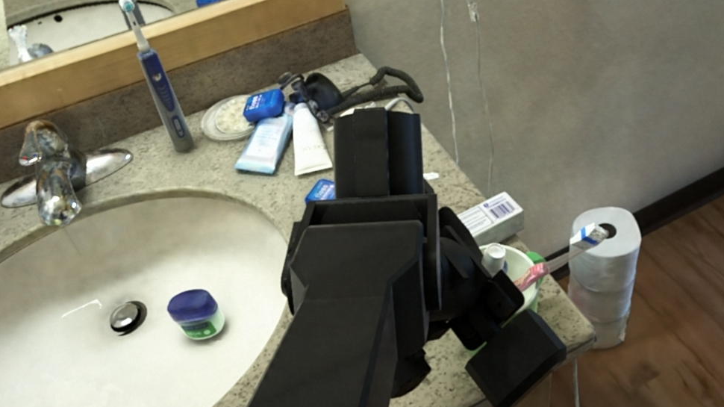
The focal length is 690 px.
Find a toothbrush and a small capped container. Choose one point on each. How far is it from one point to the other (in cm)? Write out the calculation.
Toothbrush: pixel (535, 272), depth: about 59.0 cm
Small capped container: pixel (189, 315), depth: about 80.9 cm
Gap across the image: about 37.5 cm
Depth gap = 80.9 - 59.0 = 21.9 cm
Straight-line distance = sqrt(gap across the image^2 + depth gap^2) = sqrt(37.5^2 + 21.9^2) = 43.4 cm
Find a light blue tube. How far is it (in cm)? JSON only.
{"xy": [268, 155], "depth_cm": 87.6}
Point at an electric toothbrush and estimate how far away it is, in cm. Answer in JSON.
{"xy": [154, 83], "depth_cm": 84.3}
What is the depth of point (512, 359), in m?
0.462
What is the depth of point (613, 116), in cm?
147.4
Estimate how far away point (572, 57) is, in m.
1.310
